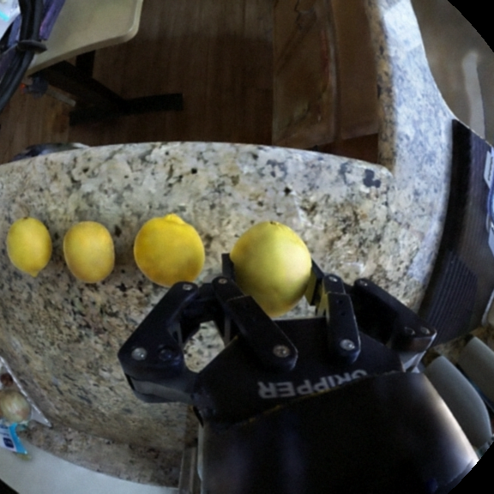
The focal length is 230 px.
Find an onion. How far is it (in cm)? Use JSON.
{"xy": [18, 401], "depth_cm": 29.1}
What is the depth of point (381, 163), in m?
0.220
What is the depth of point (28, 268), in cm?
19.4
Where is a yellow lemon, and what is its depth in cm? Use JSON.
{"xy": [157, 240], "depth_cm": 17.8}
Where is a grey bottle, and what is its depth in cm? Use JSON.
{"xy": [458, 353], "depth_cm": 29.5}
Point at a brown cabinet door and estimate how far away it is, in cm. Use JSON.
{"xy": [307, 125], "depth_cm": 53.5}
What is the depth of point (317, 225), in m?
0.231
